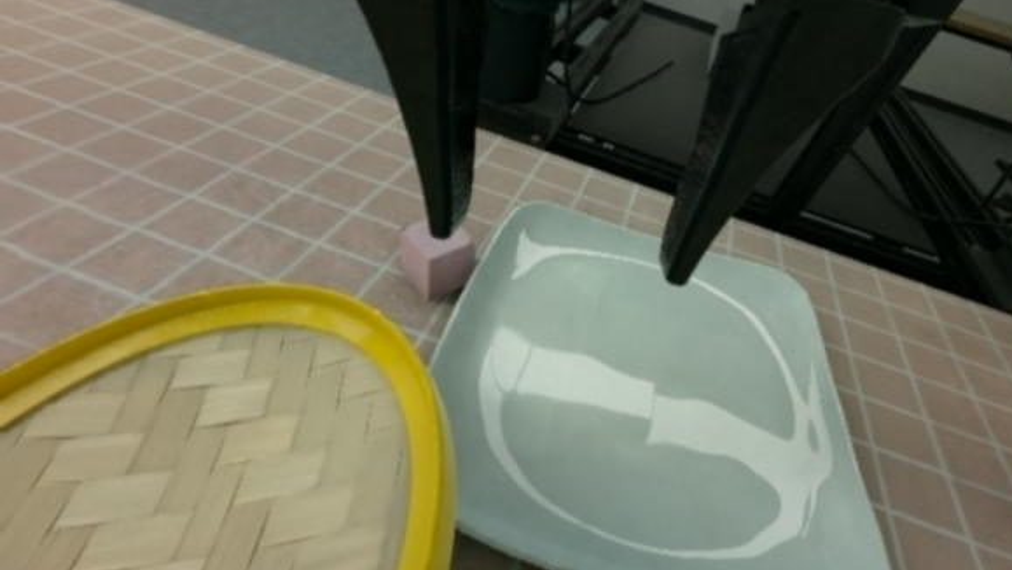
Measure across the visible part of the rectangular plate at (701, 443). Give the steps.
Real size ≈ 24.1 cm
Opposite edges: (433, 353), (863, 479)
Apparent size = sqrt((863 - 433)^2 + (479 - 353)^2) = 448 px
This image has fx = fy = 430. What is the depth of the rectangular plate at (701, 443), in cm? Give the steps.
Depth = focal length * real size / apparent size = 430 * 24.1 / 448 = 23.1 cm
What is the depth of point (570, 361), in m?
0.261
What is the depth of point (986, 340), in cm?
37.7
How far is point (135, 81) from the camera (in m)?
0.370
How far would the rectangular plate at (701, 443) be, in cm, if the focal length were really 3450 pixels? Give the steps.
Depth = focal length * real size / apparent size = 3450 * 24.1 / 448 = 185.6 cm
